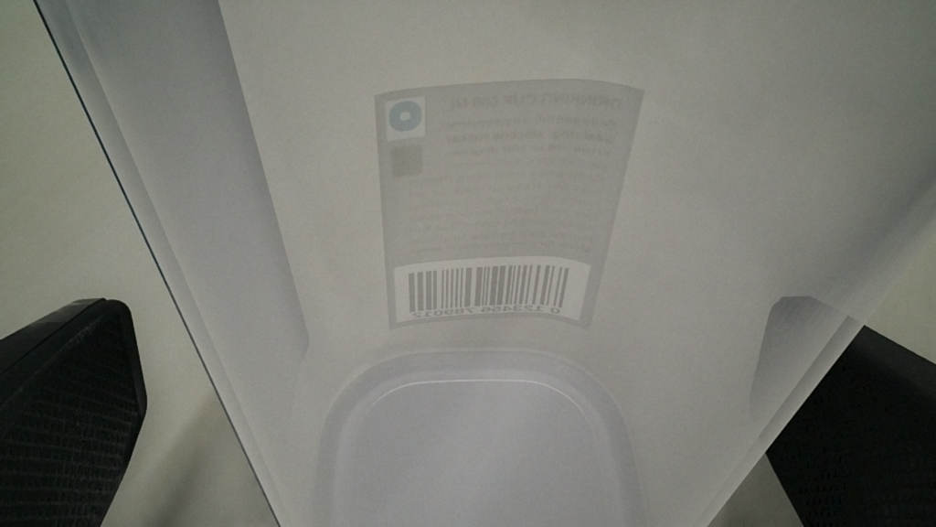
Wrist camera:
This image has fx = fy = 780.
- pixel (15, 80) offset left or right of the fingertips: Left: 119 mm
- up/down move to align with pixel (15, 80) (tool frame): Up: 15 mm
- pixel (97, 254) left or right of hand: Left
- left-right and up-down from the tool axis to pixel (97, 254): Left: 79 mm and down: 10 mm
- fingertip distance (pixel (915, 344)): 109 mm
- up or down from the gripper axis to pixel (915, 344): Down
